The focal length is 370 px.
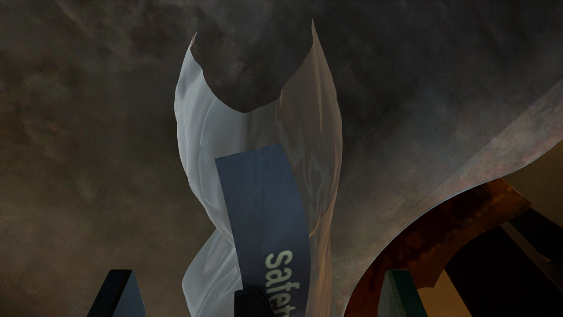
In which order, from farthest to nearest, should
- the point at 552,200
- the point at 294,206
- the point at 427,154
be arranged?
the point at 552,200 > the point at 427,154 > the point at 294,206

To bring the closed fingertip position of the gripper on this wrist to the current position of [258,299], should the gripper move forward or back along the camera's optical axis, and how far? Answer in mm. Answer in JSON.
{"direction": "back", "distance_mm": 23}

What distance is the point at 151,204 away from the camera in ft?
0.520

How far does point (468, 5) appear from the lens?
4.96 inches

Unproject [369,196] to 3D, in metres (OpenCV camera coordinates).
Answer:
(0.037, 0.016, 0.157)

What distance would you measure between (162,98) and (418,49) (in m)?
0.094

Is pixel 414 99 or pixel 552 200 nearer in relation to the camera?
pixel 414 99

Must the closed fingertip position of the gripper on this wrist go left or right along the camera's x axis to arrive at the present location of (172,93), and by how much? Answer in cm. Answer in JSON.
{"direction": "left", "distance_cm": 3.5}

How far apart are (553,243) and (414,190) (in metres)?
0.744

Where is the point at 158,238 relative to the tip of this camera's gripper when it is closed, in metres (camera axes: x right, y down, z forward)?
(-0.049, -0.001, 0.043)

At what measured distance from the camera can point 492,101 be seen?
0.140 metres

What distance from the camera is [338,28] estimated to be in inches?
5.08

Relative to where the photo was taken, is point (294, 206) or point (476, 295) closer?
point (294, 206)

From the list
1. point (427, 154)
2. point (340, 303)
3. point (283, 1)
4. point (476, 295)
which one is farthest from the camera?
point (476, 295)

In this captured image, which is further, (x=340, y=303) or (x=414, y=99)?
(x=340, y=303)

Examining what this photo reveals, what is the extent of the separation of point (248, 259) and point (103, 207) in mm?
92

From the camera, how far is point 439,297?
0.917 meters

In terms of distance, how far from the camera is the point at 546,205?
0.807m

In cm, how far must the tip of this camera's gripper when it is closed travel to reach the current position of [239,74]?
6.8

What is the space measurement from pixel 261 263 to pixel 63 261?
0.396 feet

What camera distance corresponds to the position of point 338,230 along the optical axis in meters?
0.164

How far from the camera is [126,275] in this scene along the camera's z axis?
107mm

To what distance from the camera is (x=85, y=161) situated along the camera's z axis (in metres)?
0.150

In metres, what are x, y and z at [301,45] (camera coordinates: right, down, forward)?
(0.007, -0.040, 0.131)

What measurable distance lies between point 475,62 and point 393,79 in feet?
0.096

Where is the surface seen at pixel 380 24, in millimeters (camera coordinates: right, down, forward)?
(34, -46, 128)

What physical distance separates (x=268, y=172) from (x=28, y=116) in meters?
0.112
